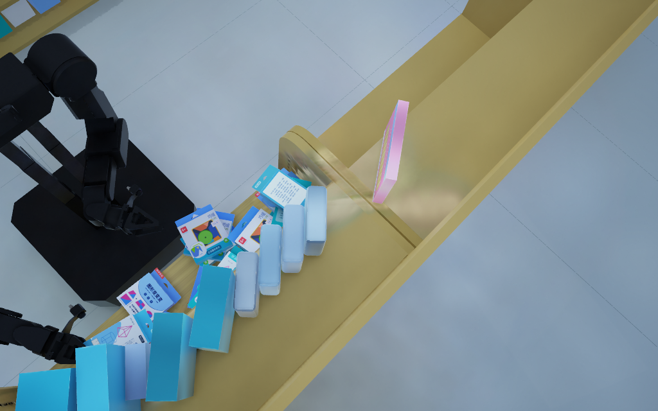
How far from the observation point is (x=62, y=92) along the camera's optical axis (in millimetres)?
1243

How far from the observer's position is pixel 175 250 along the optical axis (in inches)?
91.71

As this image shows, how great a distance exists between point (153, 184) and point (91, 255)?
0.40m

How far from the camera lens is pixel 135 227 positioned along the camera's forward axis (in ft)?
4.54

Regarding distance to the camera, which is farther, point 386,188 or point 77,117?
point 77,117

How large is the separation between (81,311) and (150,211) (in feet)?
3.39

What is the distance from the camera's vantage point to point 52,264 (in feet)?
6.97

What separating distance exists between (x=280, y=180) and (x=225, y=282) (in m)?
0.42

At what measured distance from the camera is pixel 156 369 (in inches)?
35.84

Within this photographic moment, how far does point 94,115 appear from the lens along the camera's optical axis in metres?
1.42

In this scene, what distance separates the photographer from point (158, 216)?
7.329 ft

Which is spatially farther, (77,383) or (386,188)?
(386,188)

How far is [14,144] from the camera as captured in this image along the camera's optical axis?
144.7cm

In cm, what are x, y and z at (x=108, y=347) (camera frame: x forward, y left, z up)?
(90.6, 39.8, -25.7)

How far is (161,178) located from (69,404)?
1538 mm

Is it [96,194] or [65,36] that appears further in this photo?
[96,194]

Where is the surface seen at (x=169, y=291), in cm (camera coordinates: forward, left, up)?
(144.0, 45.6, -24.8)
